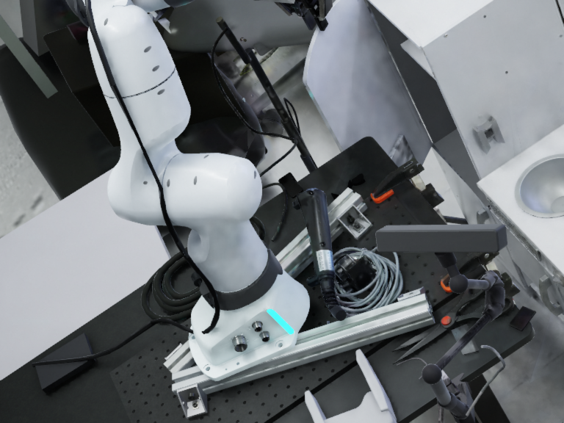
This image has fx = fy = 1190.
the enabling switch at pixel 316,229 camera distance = 206 centimeters
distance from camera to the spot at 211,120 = 337 centimeters
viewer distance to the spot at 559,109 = 242 centimeters
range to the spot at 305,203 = 209 centimeters
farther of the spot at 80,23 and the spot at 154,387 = The spot at 80,23
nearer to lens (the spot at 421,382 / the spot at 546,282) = The spot at 421,382
